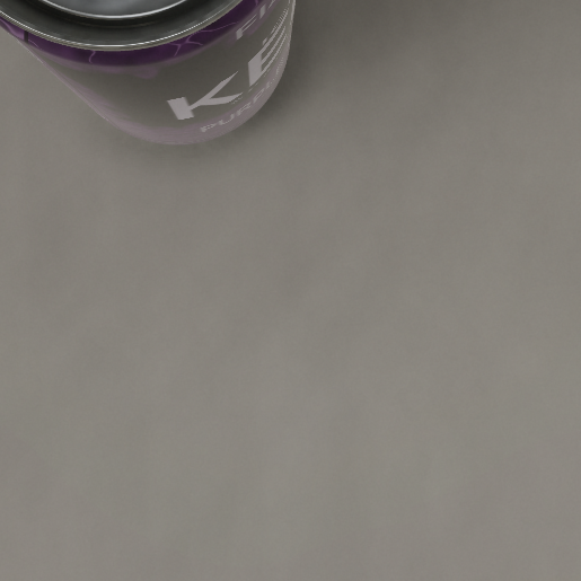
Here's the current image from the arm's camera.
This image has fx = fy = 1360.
Taking depth into account, point (431, 561) and point (27, 98) are 154 mm apart.
Point (146, 284) has a depth from the camera of 342 mm.
In this image, the depth of point (555, 164) is roughly 343 mm.
The scene depth at point (425, 475) is 344 mm.
